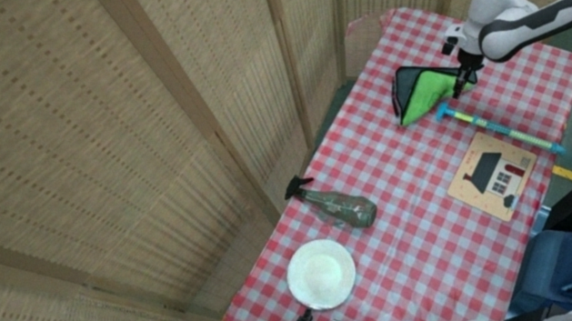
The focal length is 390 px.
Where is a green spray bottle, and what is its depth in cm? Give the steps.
Location: (336, 208)
Endpoints: (309, 202), (376, 215)
Span in the image = sqrt((376 - 309)^2 + (215 - 202)^2) = 68 px
Real span: about 21.5 cm
Depth = focal length * real span / span in the image = 390 * 21.5 / 68 = 123.3 cm
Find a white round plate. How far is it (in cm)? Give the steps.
Location: (311, 270)
Endpoints: (321, 239), (321, 309)
Span in the image = 309 - 239 = 70 px
Real span: about 20.6 cm
Depth = focal length * real span / span in the image = 390 * 20.6 / 70 = 114.8 cm
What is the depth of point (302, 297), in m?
1.12
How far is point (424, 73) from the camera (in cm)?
139.9
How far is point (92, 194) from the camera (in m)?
0.88
